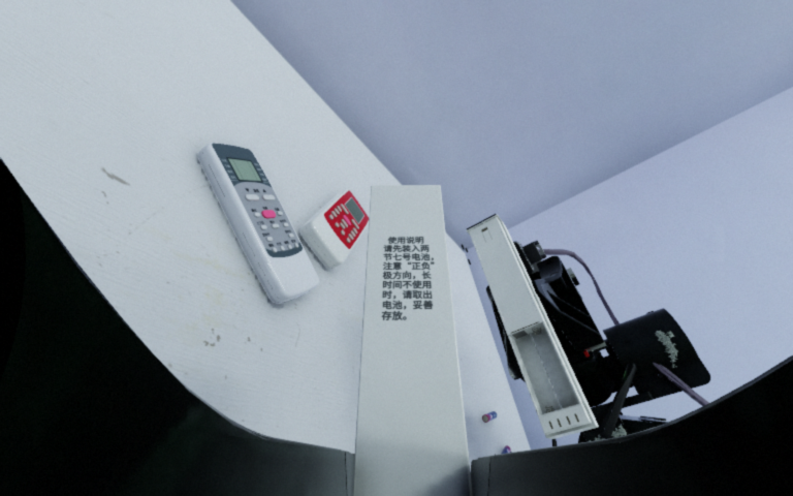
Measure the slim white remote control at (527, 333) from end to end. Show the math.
True size ≈ 15.1 cm
Edges: (476, 223), (573, 433)
Size in pixels = sqrt((573 - 476)^2 + (433 - 223)^2) = 231 px
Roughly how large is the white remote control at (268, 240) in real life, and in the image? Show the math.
True size ≈ 13.4 cm
Edges: (219, 143), (297, 296)
Size in pixels = sqrt((297 - 219)^2 + (296 - 143)^2) = 172 px
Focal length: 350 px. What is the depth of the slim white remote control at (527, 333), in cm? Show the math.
Distance = focal length * true size / size in pixels = 350 * 15.1 / 231 = 22.9 cm
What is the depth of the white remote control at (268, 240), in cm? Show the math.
Distance = focal length * true size / size in pixels = 350 * 13.4 / 172 = 27.3 cm
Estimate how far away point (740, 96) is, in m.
0.711
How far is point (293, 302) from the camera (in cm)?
28.9
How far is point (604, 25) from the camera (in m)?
0.568
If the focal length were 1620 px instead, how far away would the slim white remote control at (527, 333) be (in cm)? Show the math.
Distance = focal length * true size / size in pixels = 1620 * 15.1 / 231 = 105.9 cm
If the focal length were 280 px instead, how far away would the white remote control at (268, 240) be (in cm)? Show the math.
Distance = focal length * true size / size in pixels = 280 * 13.4 / 172 = 21.8 cm
